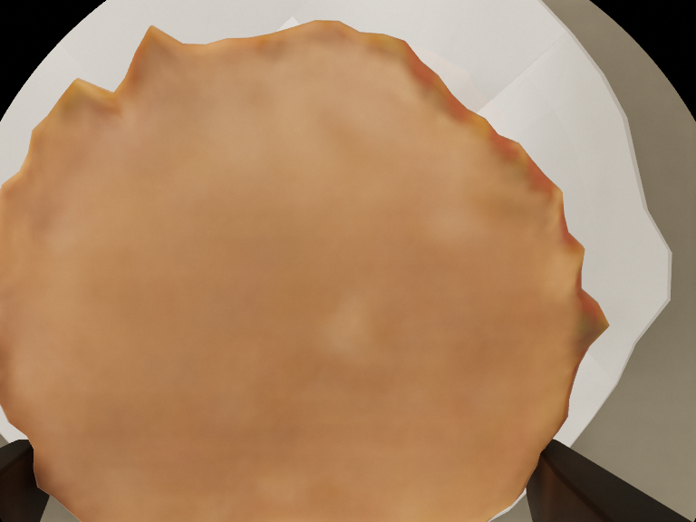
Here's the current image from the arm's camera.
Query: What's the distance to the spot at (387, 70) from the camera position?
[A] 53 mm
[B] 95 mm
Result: B
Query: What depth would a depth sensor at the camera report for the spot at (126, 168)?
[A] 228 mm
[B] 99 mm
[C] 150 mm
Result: B
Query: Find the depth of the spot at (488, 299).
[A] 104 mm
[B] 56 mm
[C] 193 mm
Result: A
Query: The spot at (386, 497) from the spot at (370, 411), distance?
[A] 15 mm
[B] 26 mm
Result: A
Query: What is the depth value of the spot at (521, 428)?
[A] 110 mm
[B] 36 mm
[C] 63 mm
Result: A
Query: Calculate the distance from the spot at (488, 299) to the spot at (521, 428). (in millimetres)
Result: 22 mm
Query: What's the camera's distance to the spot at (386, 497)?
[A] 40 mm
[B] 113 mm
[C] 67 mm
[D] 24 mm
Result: B
